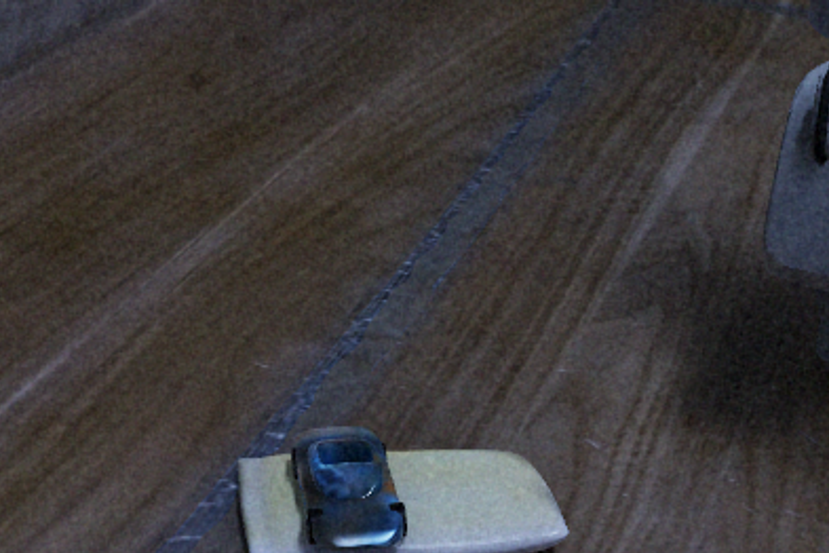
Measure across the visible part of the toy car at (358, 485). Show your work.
Physical span: about 3.1 cm
Edge pixels: (301, 498), (392, 478)
Span in pixels = sqrt((392 - 301)^2 + (498 - 478)^2) = 93 px
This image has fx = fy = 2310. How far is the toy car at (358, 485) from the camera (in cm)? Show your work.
Depth = focal length * physical span / span in pixels = 2310 * 3.1 / 93 = 77.0 cm
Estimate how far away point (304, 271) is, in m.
0.982
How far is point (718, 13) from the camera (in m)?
1.470
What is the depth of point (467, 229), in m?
1.053
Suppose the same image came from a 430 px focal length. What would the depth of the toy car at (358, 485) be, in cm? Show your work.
Depth = focal length * physical span / span in pixels = 430 * 3.1 / 93 = 14.3 cm
